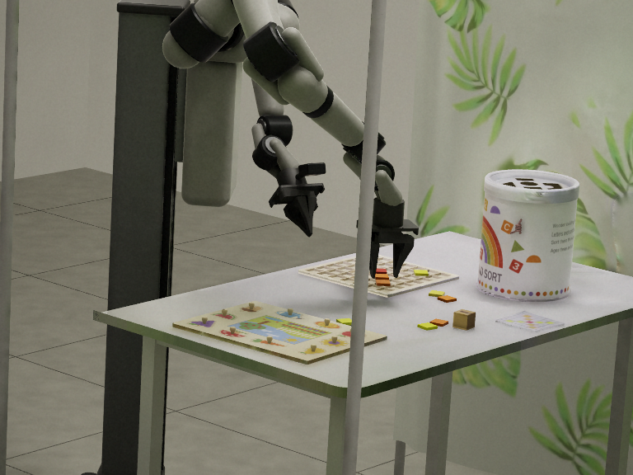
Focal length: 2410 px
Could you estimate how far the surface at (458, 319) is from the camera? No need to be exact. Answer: The depth is 4.3 meters.
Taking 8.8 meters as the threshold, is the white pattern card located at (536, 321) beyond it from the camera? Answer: No
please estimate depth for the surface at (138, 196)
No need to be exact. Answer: 4.6 meters from the camera.
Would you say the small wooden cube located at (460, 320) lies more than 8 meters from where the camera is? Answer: No
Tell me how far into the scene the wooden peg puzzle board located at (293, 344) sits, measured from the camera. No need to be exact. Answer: About 4.1 meters from the camera.
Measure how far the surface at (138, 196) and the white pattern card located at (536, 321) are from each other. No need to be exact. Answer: 0.8 meters
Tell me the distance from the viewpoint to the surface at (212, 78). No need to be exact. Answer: Somewhere near 4.5 meters.
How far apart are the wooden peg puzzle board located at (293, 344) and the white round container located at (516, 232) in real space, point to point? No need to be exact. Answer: ~0.6 meters
